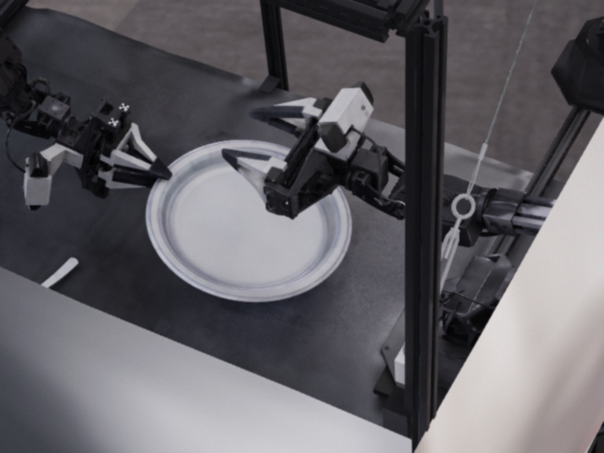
### I'd like the distance from the camera to the fork at [55, 278]. (Unit: metres) Format: JSON
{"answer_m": 2.21}

### Could you estimate how far the surface at [248, 146] is from the camera (metres)? Format: JSON
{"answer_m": 2.22}

### How far off is the surface at [384, 245] from whoever took this picture (metres)? Format: JSON
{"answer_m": 2.21}

### Distance of the surface at [271, 34] from the lens (metres)? Format: JSON
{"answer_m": 2.35}

### Measure the fork at [55, 278] to the surface at [248, 146], straight line. (Unit: metres) Format: JSON
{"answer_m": 0.31}

### Between the surface at [269, 112] and the surface at [271, 34], how far is it (metres)? Format: JSON
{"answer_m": 0.42}

